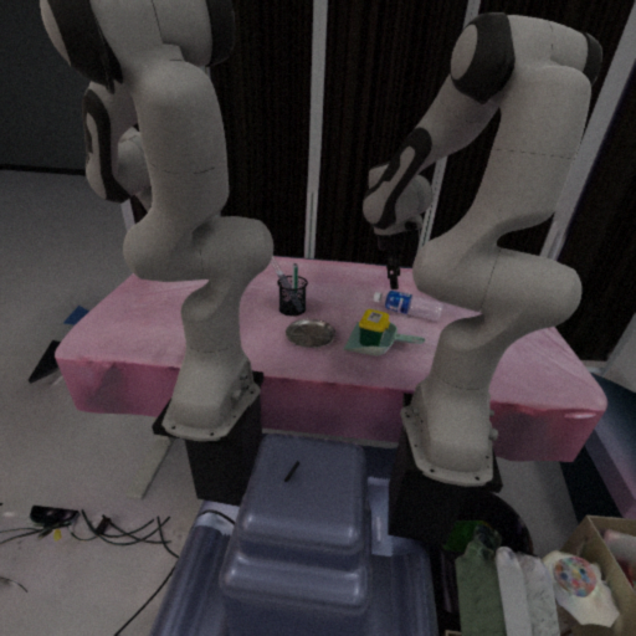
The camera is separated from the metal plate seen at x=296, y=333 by 108.8 cm.
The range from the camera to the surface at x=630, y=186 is 138.7 cm.
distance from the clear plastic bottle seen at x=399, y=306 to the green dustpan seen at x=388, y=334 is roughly 11.8 cm
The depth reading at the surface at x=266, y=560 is 62.5 cm.
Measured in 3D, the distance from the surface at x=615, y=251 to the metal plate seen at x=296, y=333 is 134.1 cm.
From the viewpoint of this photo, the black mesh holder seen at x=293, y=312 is 115.8 cm away.
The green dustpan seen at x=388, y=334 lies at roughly 110.1 cm from the camera.
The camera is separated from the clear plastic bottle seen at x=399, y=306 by 117.1 cm.
